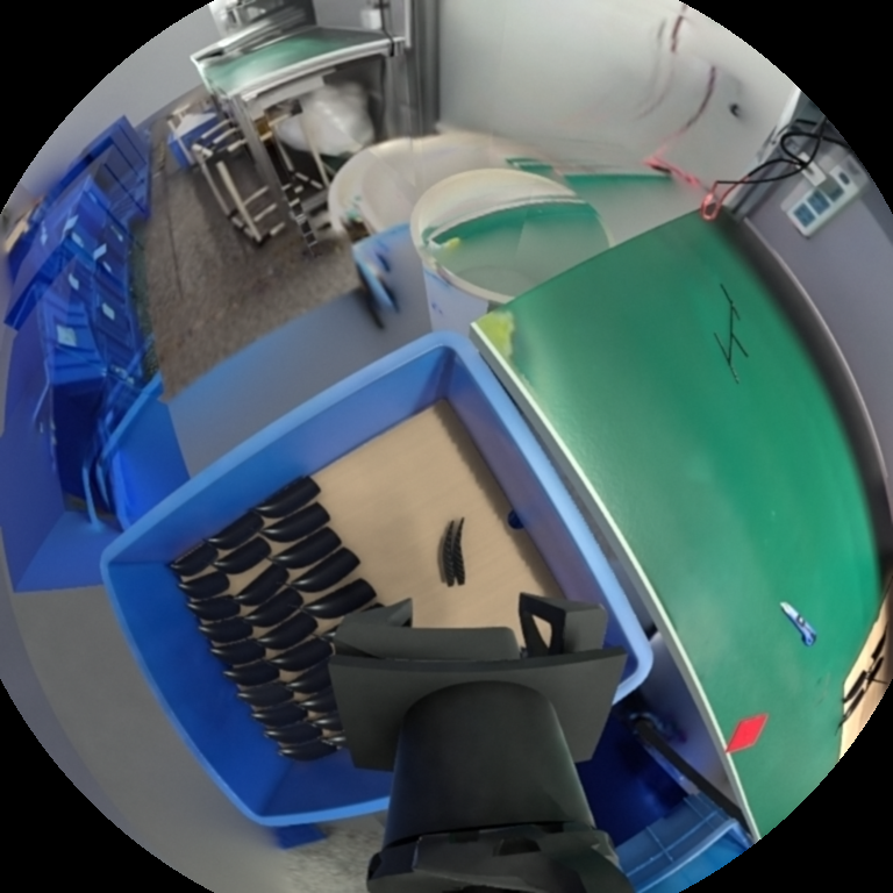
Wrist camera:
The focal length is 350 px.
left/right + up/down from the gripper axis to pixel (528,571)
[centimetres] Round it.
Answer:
right by 9 centimetres, down by 8 centimetres
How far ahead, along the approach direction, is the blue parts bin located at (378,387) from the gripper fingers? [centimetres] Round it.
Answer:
14 centimetres
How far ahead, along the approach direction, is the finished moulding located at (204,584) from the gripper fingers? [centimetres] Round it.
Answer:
20 centimetres
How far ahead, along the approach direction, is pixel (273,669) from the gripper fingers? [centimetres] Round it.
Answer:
17 centimetres
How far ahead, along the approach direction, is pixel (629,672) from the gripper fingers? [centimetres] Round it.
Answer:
6 centimetres
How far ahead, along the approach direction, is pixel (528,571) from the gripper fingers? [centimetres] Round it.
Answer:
21 centimetres
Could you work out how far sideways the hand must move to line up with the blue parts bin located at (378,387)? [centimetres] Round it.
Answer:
left by 8 centimetres
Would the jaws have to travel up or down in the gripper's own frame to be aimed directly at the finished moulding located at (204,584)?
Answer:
down
